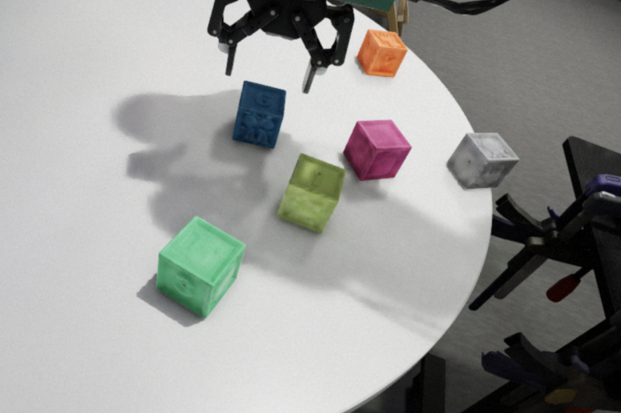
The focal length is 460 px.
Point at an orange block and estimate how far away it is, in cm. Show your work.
Location: (378, 58)
Edge pixels: (372, 75), (391, 32)
Span in the image = √((391 − 372)² + (75 − 32)²) = 47 px
Real span ≈ 8.1 cm
Depth = focal length × real span / span in the image = 460 × 8.1 / 47 = 79.3 cm
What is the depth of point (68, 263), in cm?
40.8
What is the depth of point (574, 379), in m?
0.489
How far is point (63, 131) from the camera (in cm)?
51.4
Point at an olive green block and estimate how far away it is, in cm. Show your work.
Location: (307, 190)
Edge pixels: (301, 225), (324, 161)
Span in the image = √((324 − 301)² + (225 − 161)²) = 68 px
Real span ≈ 7.4 cm
Depth = focal length × real span / span in the image = 460 × 7.4 / 68 = 50.1 cm
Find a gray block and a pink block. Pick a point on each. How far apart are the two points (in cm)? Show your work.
Gray block: at (487, 170), depth ≈ 59.8 cm
Pink block: at (383, 158), depth ≈ 55.8 cm
Difference in the image plane ≈ 14.5 cm
Depth difference = 59.8 − 55.8 = 4.0 cm
Distance = √(difference in the image plane² + depth difference²) = √(14.5² + 4.0²) = 15.0 cm
